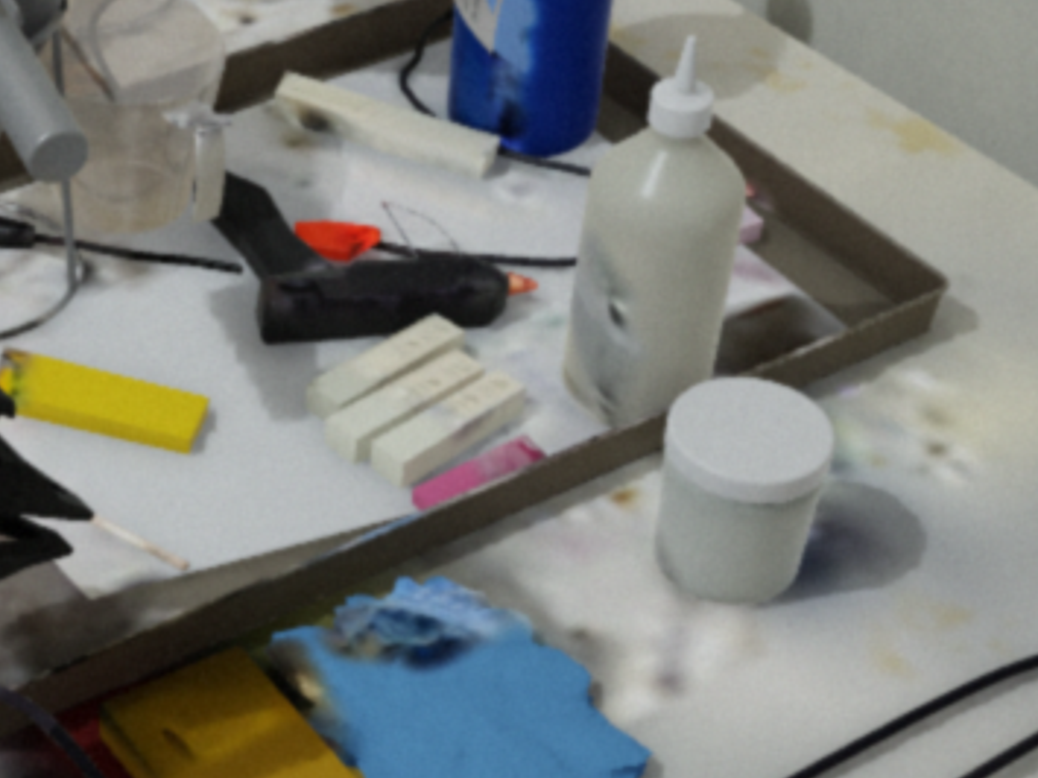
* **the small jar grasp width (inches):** 2.9
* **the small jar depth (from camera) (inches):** 41.0
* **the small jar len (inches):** 4.3
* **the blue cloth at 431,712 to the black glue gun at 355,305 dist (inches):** 11.2
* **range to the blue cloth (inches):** 40.2
